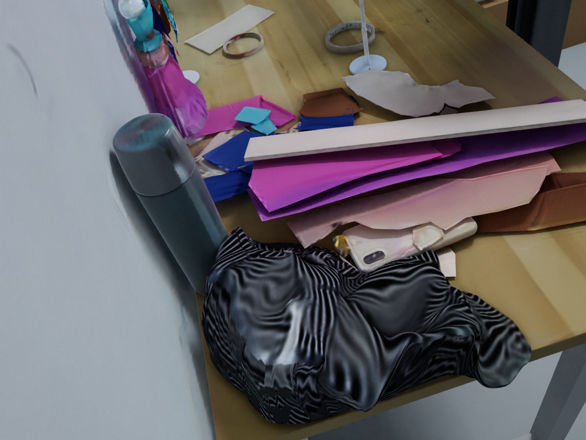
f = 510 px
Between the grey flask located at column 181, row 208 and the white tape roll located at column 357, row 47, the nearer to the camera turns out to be the grey flask.
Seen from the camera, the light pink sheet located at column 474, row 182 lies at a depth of 622 millimeters.
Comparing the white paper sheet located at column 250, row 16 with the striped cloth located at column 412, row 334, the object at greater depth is the white paper sheet.
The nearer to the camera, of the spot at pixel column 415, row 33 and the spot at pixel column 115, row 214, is the spot at pixel column 115, row 214.
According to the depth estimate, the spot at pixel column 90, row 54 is 522 millimeters from the camera.
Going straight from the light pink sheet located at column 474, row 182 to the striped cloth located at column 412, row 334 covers 252 millimeters.
